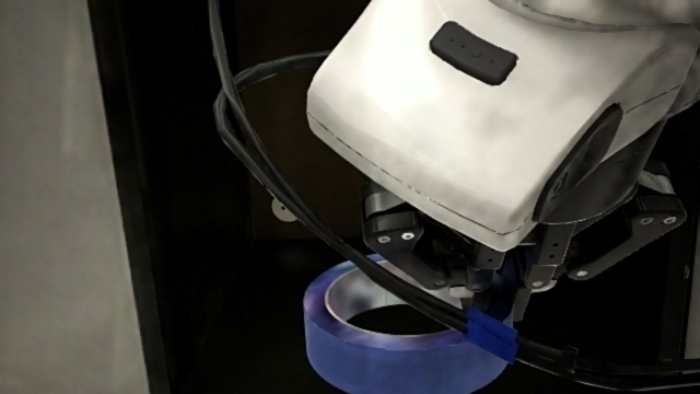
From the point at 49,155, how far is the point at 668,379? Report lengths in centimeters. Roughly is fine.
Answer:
Around 32 centimeters.
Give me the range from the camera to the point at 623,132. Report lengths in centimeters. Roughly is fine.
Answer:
18 centimeters or so.
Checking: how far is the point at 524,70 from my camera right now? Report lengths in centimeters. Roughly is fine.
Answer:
I'd say 16 centimeters.
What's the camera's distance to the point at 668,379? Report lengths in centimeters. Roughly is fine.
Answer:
I'd estimate 21 centimeters.
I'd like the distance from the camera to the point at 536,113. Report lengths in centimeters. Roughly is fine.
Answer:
It's about 16 centimeters away.
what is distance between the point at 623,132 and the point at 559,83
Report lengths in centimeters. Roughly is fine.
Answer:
approx 3 centimeters
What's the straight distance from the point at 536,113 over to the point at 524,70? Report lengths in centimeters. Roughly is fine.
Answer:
It comes to 1 centimeter.
